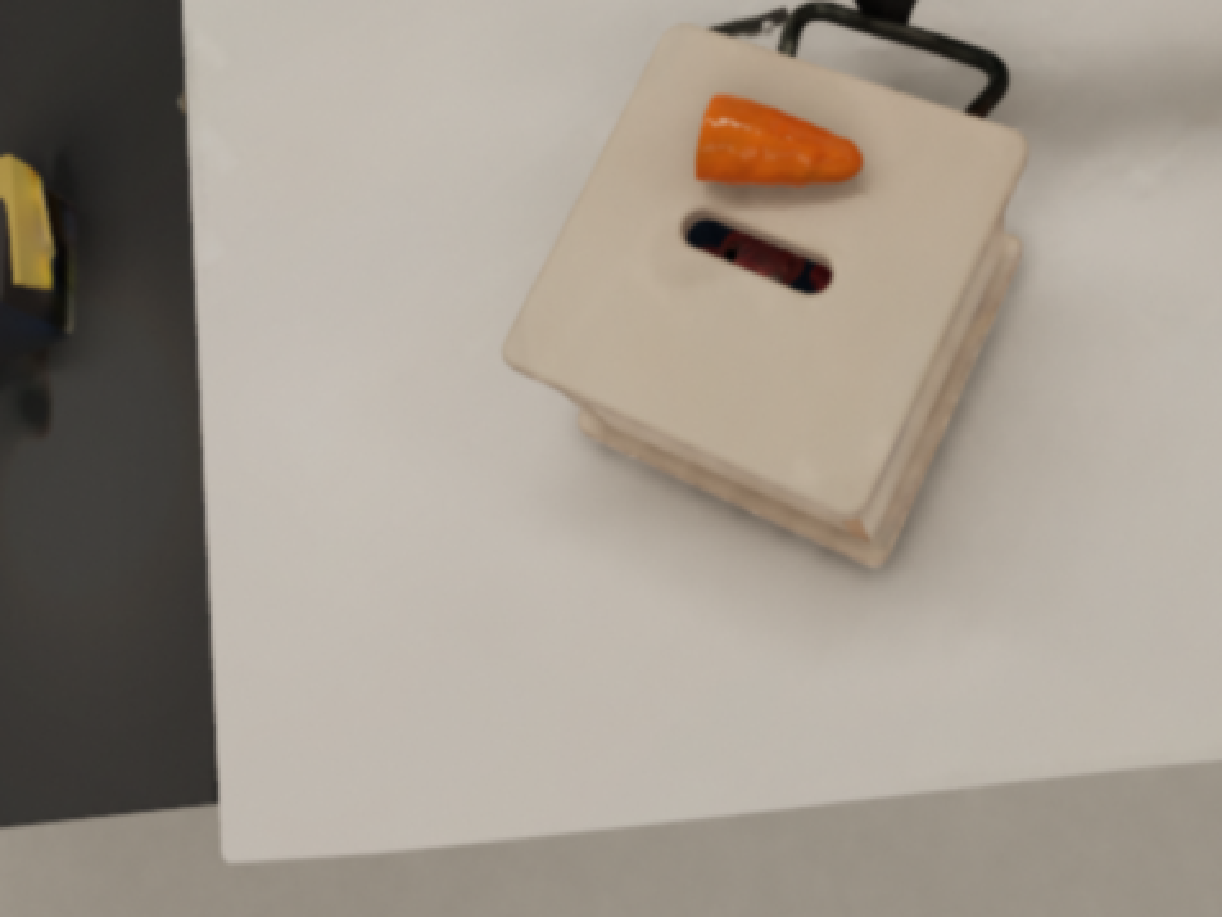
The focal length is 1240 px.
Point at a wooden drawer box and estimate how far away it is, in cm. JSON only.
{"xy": [774, 394], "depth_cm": 44.3}
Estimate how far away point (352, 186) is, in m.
0.65
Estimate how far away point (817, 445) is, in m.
0.43
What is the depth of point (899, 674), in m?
0.51
